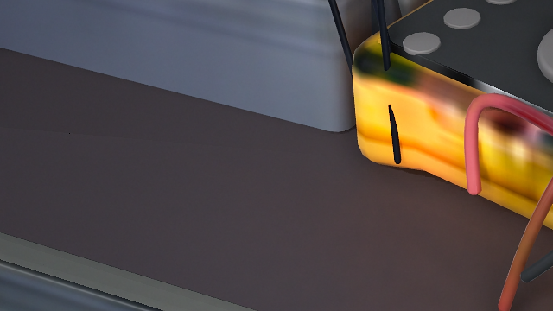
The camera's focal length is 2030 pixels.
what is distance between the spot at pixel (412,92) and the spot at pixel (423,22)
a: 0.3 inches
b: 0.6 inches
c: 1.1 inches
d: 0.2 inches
c
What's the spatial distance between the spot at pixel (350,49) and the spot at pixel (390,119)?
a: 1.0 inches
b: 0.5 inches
a
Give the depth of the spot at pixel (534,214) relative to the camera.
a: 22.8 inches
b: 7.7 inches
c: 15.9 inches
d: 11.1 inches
a
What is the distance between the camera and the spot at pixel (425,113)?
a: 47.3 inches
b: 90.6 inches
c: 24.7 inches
c
